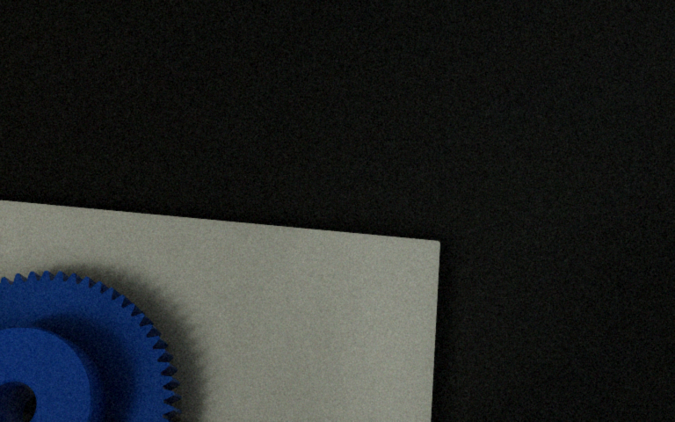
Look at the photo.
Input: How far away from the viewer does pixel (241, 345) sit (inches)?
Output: Around 7.1 inches
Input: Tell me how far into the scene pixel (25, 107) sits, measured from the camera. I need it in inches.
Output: Around 8.1 inches
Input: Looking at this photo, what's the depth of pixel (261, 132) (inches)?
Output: Around 8.1 inches
